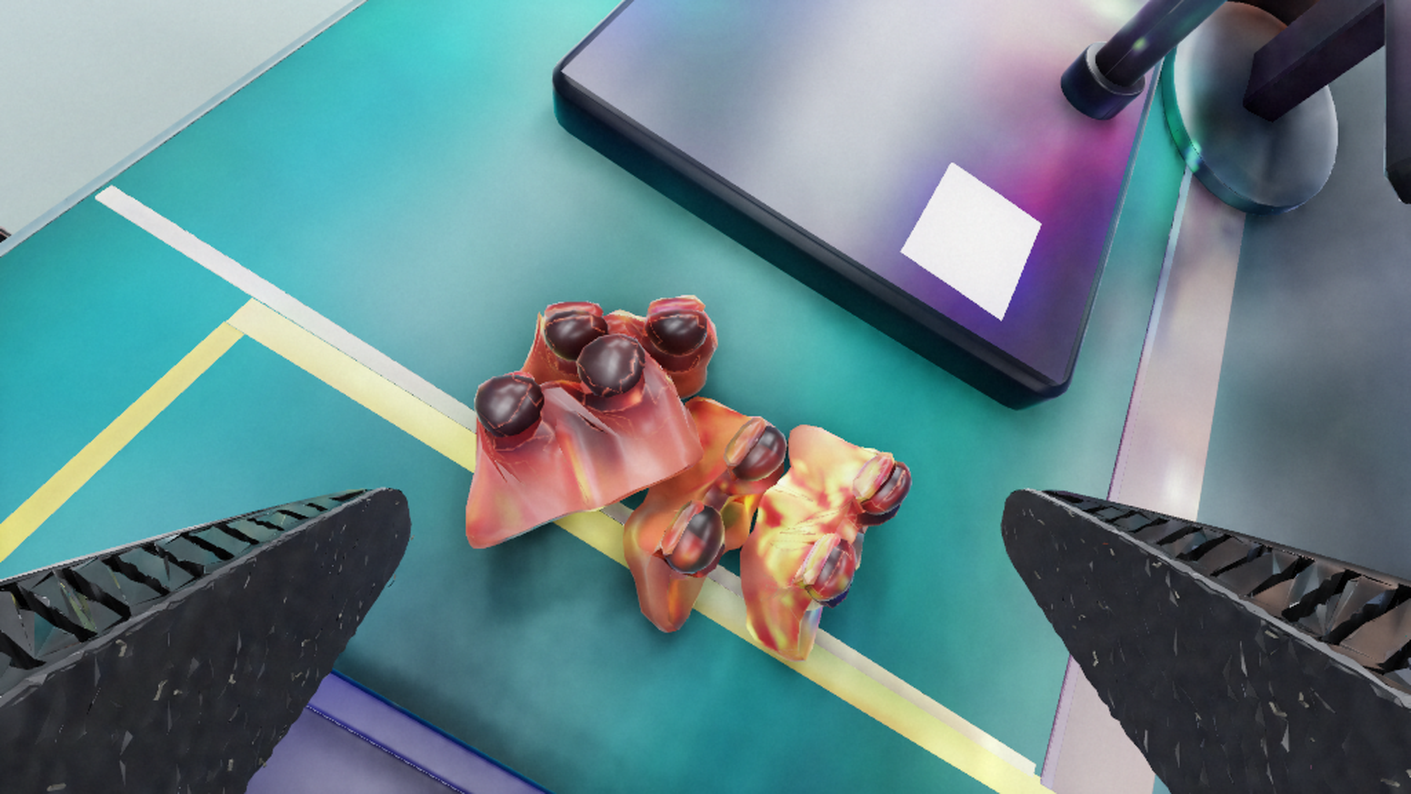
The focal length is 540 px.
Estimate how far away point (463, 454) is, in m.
0.187
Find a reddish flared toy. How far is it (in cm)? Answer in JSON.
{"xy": [576, 459], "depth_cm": 15.6}
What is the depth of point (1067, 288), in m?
0.239
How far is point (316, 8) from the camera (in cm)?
115.2
